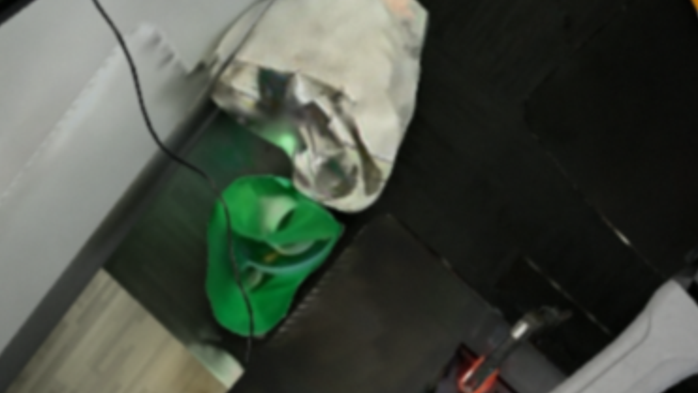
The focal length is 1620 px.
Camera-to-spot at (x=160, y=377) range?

2.80m

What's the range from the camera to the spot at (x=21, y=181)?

2.37m

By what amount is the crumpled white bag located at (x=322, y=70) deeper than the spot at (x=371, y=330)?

0.90m

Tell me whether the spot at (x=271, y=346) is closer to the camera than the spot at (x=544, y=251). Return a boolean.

True

